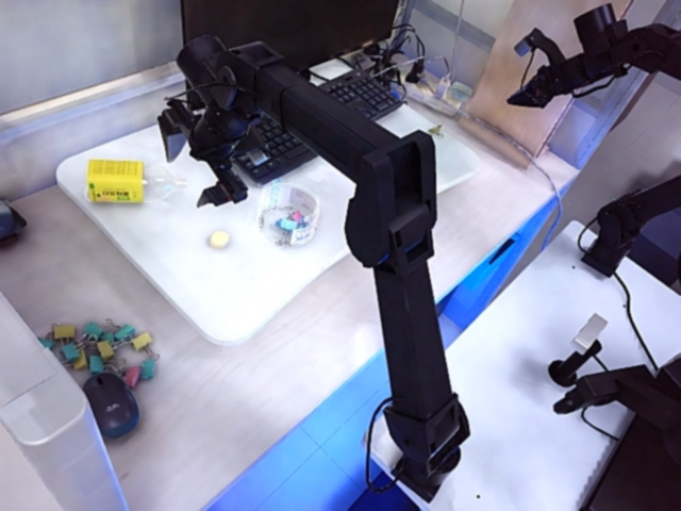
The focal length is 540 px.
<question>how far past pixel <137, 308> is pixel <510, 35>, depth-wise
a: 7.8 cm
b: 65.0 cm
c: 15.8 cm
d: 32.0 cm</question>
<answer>d</answer>
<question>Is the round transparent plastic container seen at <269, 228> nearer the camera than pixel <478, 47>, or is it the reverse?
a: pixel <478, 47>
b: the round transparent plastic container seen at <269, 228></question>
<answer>b</answer>
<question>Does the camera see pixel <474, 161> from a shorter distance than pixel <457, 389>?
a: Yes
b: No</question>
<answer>b</answer>
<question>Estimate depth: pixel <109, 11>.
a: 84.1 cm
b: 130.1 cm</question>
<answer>a</answer>
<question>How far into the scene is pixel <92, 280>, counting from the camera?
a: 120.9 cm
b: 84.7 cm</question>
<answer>b</answer>
